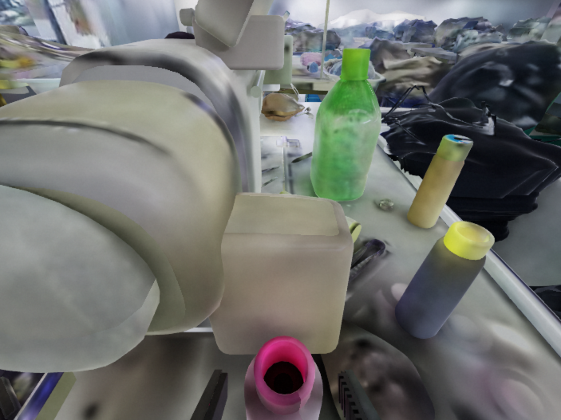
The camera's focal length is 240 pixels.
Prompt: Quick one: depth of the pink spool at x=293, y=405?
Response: 9.2 centimetres.

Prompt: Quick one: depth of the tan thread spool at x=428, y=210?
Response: 32.6 centimetres.

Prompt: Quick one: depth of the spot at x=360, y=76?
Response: 30.7 centimetres.

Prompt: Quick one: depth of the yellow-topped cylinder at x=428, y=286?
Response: 19.1 centimetres.

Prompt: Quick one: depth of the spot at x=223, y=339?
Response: 13.8 centimetres.

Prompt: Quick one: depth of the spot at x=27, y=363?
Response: 7.2 centimetres.

